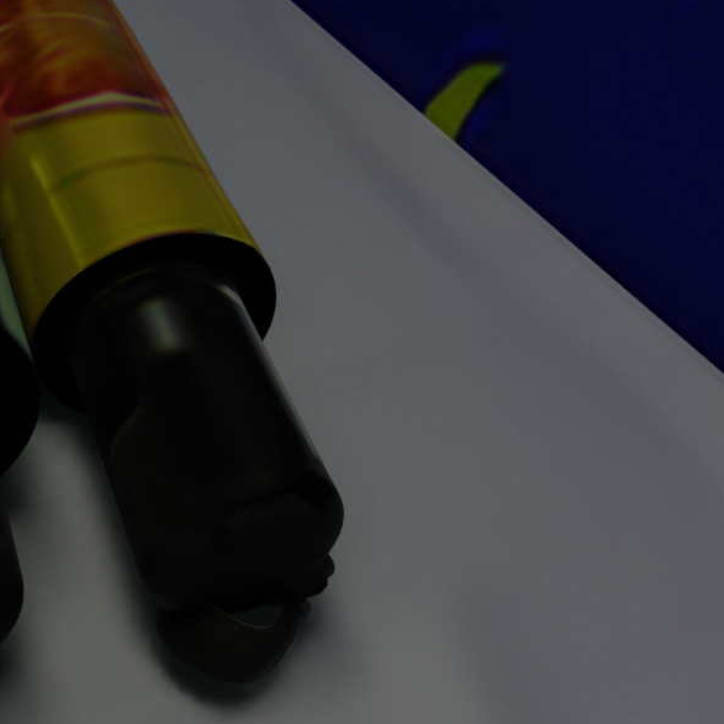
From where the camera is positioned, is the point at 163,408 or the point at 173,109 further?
the point at 173,109

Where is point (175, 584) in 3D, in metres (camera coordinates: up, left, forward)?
(-0.033, 0.028, 0.145)

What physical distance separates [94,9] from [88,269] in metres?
0.086

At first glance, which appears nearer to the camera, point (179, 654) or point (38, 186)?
point (179, 654)

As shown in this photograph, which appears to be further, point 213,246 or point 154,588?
point 213,246

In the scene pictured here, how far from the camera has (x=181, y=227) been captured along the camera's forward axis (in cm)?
17.2

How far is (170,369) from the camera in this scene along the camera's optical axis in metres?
0.157

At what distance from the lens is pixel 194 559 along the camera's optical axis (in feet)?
0.467

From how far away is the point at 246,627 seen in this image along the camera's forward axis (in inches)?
5.87

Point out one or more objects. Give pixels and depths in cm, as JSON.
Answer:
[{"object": "yellow umbrella", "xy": [137, 357], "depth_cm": 16.0}]

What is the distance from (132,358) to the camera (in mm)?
161

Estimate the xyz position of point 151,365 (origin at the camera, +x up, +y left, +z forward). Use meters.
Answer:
(-0.001, 0.034, 0.158)

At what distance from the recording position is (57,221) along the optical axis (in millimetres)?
177

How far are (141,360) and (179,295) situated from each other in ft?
0.050

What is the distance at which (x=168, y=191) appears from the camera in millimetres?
179

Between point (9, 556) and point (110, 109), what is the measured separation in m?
0.101

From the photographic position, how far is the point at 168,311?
166 mm

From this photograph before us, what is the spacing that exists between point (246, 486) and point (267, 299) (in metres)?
0.063
